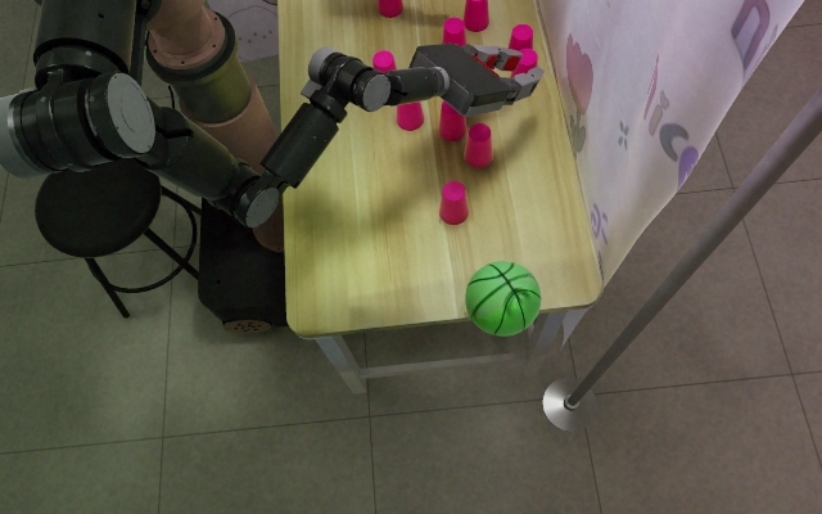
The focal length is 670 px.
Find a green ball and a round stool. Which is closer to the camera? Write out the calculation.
Green ball: at (513, 289), depth ≈ 110.9 cm
Round stool: at (93, 216), depth ≈ 168.0 cm
Compare the depths: 110.9 < 168.0
Closer to the camera: green ball
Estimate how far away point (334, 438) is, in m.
1.886
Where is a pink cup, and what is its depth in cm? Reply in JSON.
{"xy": [478, 139], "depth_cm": 127.8}
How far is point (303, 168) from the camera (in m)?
0.973
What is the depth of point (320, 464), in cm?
186.1
